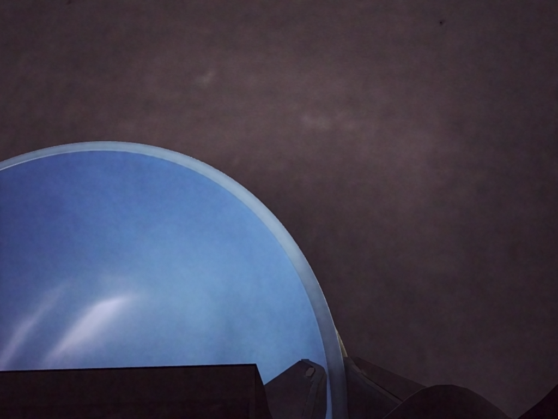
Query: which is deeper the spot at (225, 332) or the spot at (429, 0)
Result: The spot at (429, 0).
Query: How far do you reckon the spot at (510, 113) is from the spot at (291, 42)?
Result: 119 mm.
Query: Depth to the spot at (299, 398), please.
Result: 76 mm.
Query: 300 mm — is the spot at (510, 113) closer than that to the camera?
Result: Yes.
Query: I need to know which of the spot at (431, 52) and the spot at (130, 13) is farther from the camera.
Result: The spot at (130, 13).
